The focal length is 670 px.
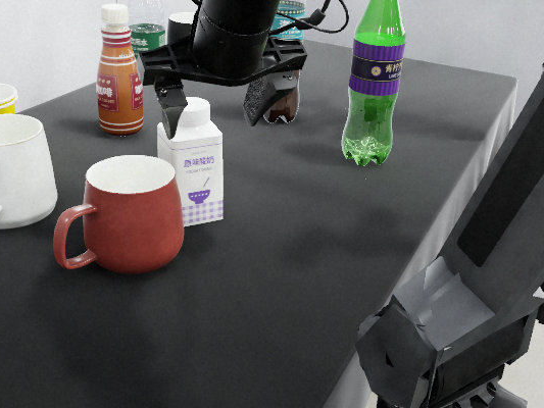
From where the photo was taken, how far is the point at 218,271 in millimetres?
626

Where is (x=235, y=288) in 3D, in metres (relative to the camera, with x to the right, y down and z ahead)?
(-0.033, 0.076, 0.605)

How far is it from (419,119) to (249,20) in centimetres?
56.5

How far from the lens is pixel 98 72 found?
33.72 inches

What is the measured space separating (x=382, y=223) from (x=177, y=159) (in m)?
0.23

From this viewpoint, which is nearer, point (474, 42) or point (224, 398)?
point (224, 398)

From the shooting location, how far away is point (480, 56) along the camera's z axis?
127.9 cm

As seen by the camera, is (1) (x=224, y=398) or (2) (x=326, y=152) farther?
(2) (x=326, y=152)

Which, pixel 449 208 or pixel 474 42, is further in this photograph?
pixel 474 42

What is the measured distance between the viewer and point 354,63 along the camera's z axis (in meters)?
0.79

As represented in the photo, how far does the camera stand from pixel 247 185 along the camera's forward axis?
78.5cm

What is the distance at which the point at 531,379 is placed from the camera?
1598 millimetres

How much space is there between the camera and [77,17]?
1008mm

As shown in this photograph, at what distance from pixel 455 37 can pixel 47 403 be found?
1.06 meters

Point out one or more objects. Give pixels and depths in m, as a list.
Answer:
- red mug [131,241]: 0.584 m
- orange coffee bottle [127,105]: 0.865 m
- green soda bottle [364,110]: 0.807 m

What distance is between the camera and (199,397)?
0.48 m

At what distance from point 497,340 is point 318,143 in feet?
1.79

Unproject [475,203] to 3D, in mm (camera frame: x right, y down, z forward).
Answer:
(101, 0, 331)
